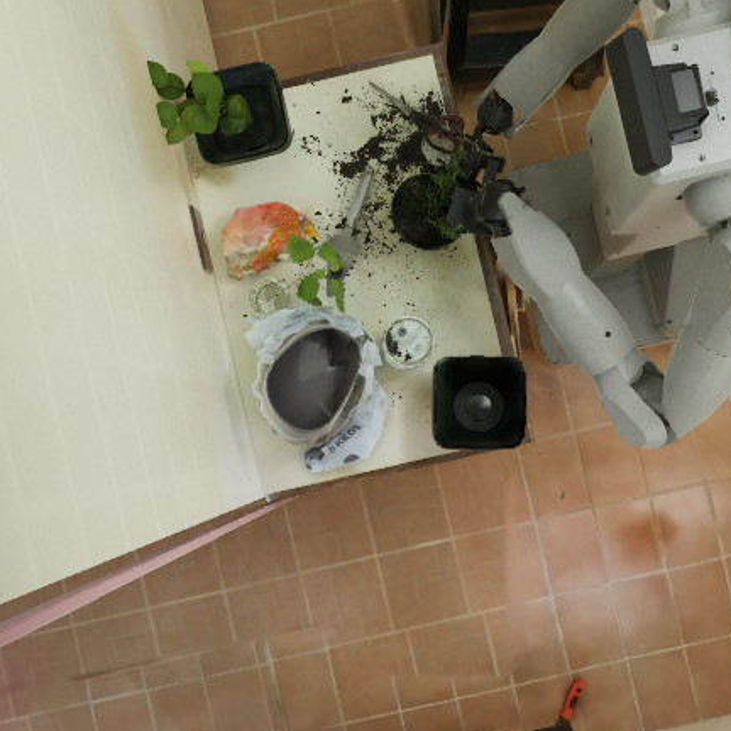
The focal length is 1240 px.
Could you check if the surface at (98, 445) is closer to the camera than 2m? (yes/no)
Yes
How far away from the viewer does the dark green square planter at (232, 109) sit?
2.19m
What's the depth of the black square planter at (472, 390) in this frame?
2.34m
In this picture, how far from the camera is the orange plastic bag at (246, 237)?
2.31m
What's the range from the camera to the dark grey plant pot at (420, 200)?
2.21m
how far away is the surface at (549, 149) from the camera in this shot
3.30m
